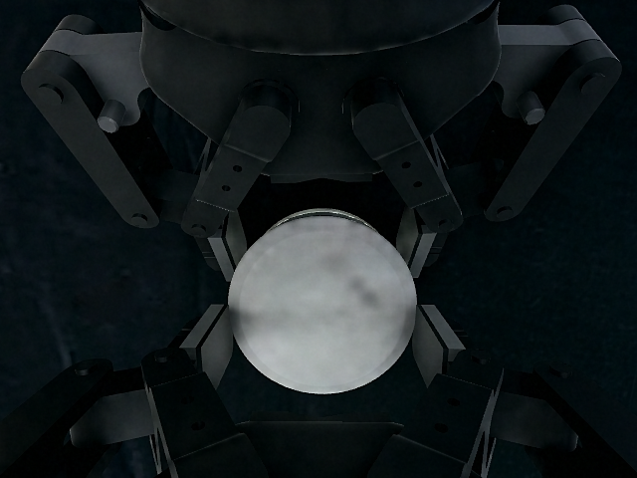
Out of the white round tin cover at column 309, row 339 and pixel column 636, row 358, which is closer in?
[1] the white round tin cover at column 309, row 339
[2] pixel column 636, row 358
1
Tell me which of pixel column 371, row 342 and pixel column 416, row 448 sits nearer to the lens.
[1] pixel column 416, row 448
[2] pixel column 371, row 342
1
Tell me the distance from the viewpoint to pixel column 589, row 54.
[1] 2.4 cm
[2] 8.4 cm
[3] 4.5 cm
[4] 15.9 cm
2
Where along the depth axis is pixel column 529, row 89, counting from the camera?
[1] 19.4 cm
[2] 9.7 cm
2
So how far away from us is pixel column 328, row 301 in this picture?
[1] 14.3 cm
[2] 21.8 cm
1
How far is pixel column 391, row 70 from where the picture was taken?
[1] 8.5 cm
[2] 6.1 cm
1
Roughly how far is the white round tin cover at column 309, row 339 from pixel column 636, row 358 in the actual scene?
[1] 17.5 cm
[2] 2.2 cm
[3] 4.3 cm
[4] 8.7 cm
1
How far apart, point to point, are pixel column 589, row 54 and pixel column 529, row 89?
1.5 cm
